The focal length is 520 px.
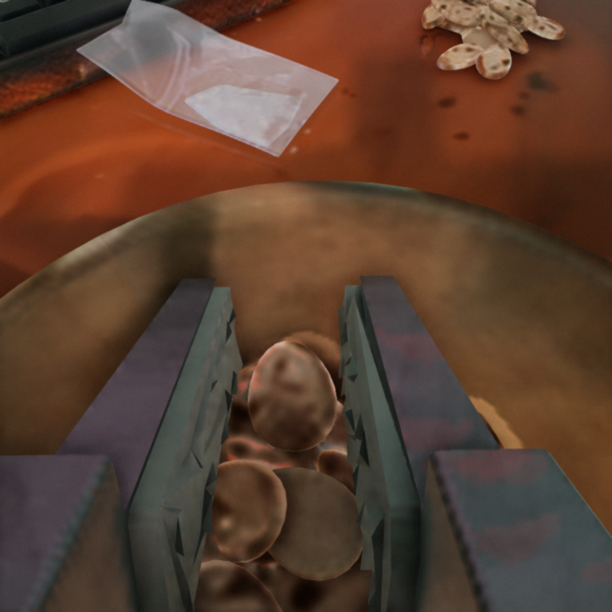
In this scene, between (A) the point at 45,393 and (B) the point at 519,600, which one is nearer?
(B) the point at 519,600

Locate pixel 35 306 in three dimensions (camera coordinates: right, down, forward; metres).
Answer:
(-0.034, 0.000, 0.065)

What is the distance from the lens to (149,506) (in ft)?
0.113

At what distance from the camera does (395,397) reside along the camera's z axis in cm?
4.4

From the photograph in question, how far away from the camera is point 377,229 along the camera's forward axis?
7.8 cm

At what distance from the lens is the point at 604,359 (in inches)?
2.81

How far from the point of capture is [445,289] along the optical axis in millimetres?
82

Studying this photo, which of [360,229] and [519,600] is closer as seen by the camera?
[519,600]

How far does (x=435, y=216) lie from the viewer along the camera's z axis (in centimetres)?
7.4

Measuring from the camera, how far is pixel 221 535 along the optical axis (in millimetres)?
68

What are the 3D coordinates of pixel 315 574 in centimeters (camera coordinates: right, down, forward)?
(0.1, 3.3, 6.5)

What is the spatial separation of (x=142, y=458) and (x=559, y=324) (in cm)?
6.1

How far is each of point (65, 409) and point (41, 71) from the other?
161 mm

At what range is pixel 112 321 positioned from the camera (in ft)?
0.247

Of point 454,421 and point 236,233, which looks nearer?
point 454,421

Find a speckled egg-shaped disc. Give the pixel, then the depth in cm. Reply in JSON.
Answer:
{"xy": [275, 391], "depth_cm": 8.1}
